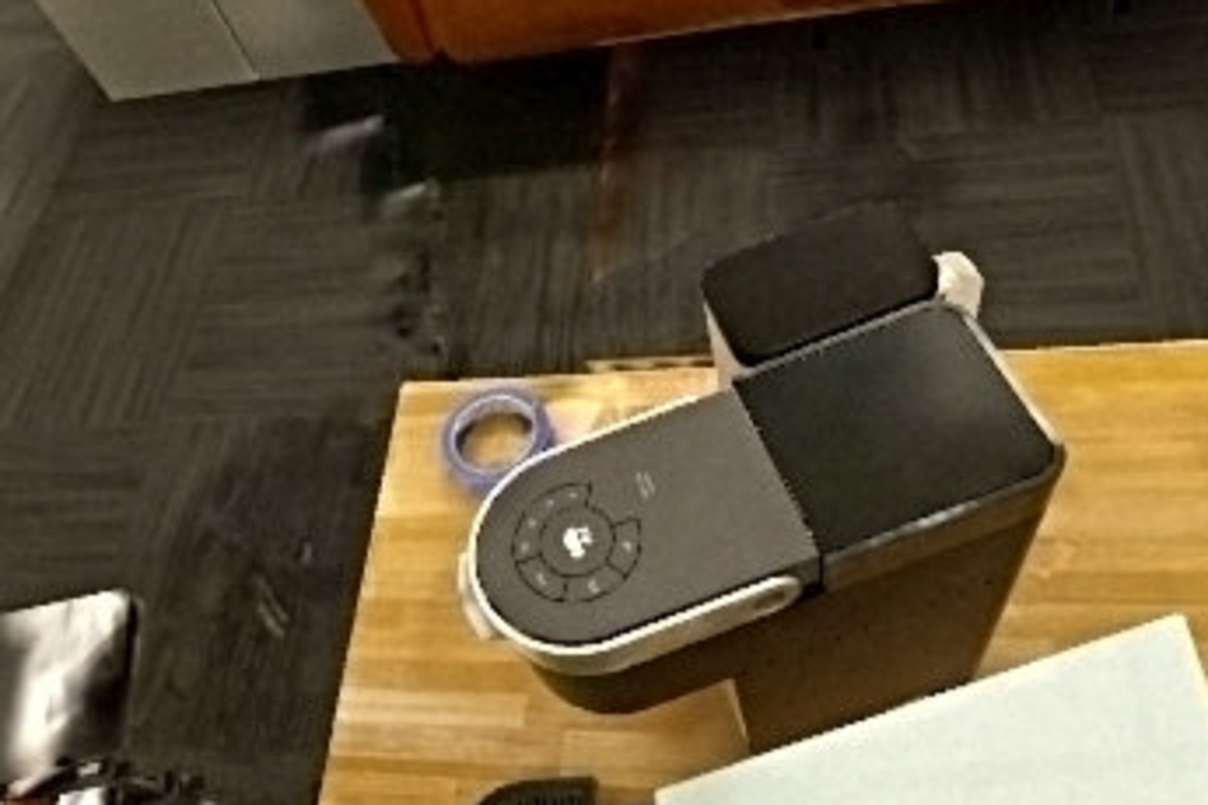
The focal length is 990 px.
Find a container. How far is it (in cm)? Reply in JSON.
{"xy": [863, 257], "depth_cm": 55.5}
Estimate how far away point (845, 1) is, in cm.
187.9
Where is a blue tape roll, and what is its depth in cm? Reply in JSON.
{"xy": [509, 400], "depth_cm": 92.3}
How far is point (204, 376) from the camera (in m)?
2.097
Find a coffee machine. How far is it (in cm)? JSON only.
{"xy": [891, 484], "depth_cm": 48.3}
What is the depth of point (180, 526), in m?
1.912
